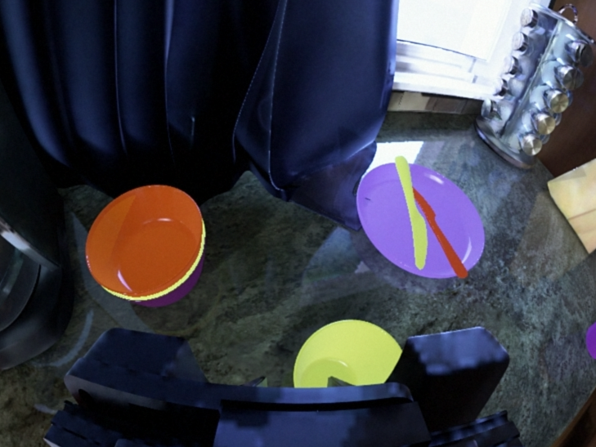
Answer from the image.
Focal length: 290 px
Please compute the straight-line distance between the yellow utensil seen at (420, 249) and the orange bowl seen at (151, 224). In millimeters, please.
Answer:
313
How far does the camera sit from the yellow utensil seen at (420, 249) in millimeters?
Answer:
321
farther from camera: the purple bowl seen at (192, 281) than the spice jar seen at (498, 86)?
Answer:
no
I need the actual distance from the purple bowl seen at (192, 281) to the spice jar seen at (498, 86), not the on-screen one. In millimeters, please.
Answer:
636
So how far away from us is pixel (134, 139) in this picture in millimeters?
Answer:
340
